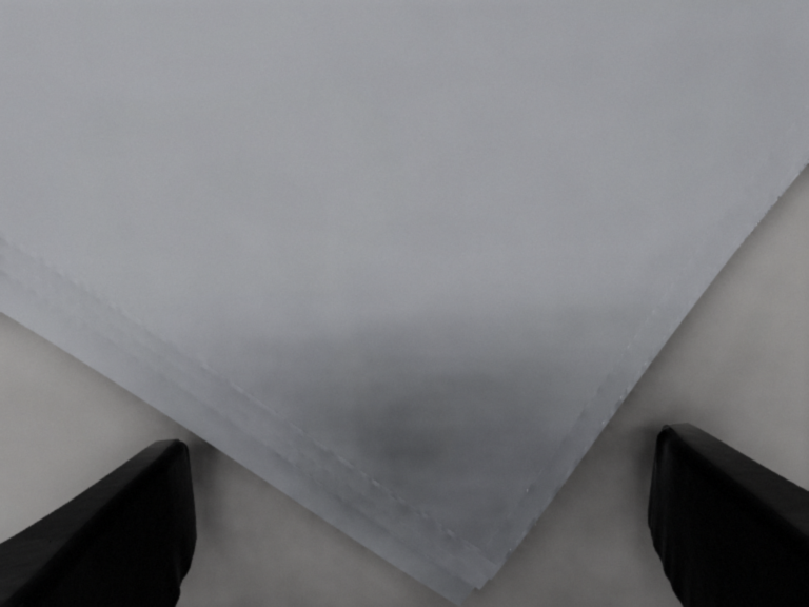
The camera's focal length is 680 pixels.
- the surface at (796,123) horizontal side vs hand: Right
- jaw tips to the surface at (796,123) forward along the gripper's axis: 0.2 in
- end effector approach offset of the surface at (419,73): 0.2 in
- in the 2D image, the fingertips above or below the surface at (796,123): Below
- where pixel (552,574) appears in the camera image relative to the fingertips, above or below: Below
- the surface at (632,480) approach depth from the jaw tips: 0.4 in
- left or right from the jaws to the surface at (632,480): Right
